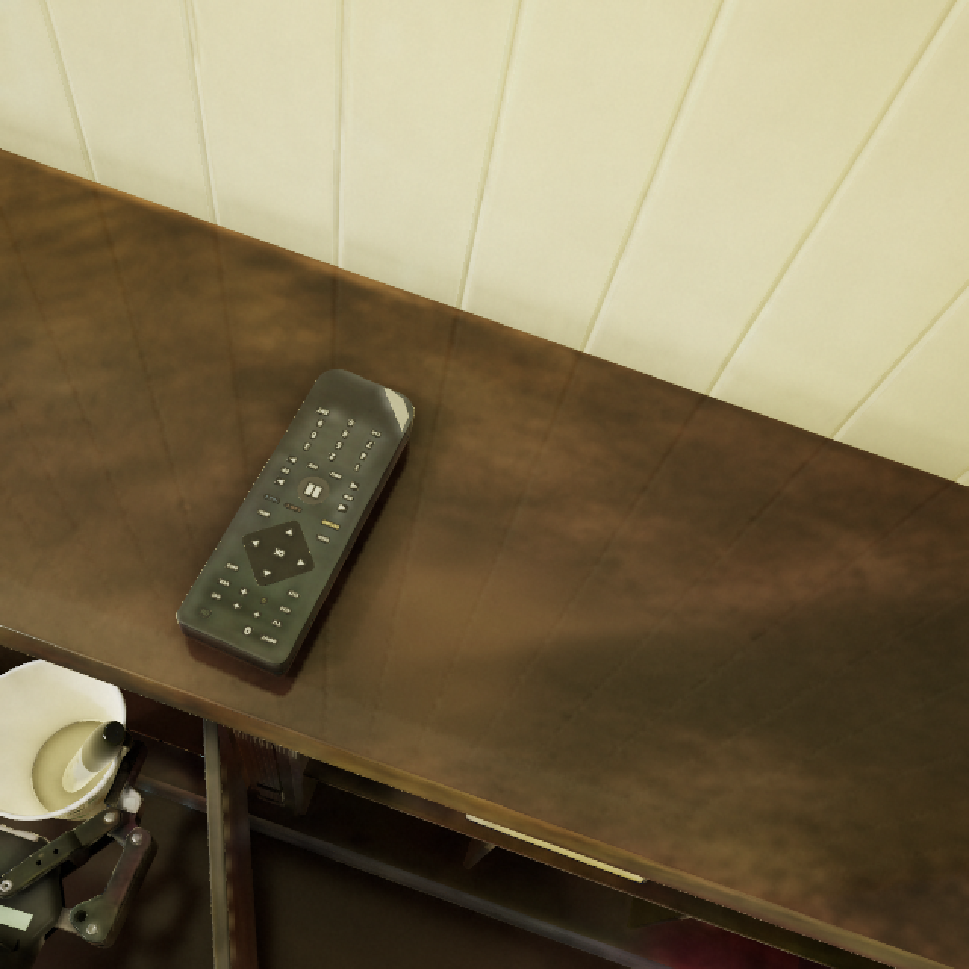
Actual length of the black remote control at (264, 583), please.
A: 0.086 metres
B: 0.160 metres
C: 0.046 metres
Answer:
B: 0.160 metres
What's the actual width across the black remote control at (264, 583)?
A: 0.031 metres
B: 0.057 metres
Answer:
B: 0.057 metres
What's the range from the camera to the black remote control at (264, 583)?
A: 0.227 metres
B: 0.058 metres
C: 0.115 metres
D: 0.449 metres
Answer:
D: 0.449 metres
